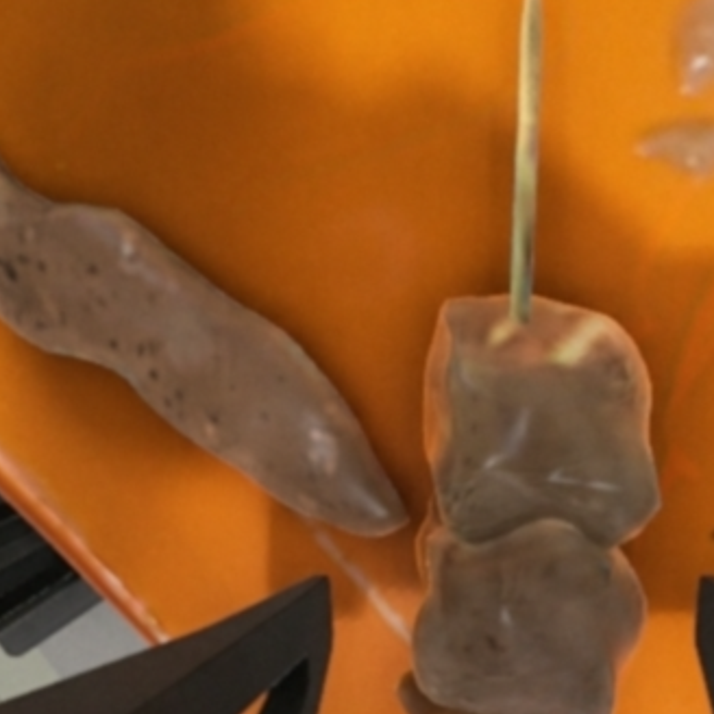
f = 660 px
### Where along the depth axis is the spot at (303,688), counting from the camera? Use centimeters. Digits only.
10.7

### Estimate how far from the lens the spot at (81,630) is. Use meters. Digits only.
0.789

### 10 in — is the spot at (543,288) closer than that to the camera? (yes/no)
Yes

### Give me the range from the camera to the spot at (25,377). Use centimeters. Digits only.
16.0

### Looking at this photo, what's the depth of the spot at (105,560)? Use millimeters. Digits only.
160

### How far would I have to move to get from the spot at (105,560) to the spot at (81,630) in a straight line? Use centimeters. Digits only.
71.1

